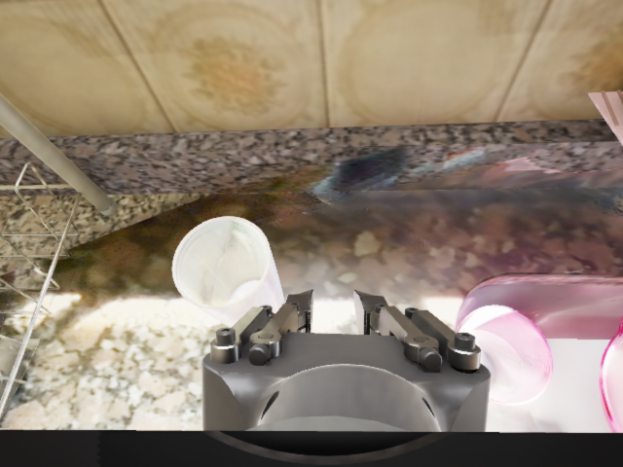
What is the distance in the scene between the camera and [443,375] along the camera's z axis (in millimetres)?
119

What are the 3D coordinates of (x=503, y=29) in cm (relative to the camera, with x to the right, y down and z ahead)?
(13.5, -14.3, 27.2)

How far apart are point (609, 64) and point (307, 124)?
0.242 metres

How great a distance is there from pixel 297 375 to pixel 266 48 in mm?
264

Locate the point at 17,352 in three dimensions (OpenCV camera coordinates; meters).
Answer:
(-0.266, 0.108, 0.346)

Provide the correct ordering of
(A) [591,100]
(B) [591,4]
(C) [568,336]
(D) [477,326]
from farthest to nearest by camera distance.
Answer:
(C) [568,336], (D) [477,326], (A) [591,100], (B) [591,4]

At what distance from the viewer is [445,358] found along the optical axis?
130 mm

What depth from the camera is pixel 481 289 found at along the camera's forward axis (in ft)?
1.269

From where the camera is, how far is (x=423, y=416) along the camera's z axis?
0.086 meters

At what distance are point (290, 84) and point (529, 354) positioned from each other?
1.100 feet

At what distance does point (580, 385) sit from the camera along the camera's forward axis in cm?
42.3

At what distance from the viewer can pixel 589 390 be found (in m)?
0.420

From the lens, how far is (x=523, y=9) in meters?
0.259

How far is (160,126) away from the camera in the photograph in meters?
0.374

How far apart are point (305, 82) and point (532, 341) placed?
0.316 meters

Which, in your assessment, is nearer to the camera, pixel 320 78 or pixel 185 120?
pixel 320 78

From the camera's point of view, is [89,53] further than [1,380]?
No
